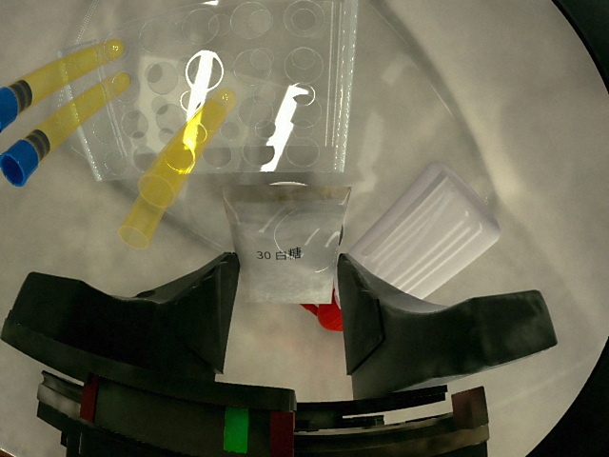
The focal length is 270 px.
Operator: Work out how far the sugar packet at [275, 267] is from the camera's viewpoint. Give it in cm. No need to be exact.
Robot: 15 cm or so.
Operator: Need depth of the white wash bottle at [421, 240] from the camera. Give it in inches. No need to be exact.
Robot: The white wash bottle at [421, 240] sits about 5 in away.
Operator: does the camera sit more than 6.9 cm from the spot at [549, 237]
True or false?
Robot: True.
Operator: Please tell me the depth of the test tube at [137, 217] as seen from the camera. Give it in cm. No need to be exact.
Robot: Somewhere near 8 cm.
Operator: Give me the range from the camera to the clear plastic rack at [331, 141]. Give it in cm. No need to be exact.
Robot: I'd say 11 cm.
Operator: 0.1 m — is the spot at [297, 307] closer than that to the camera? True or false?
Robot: False.
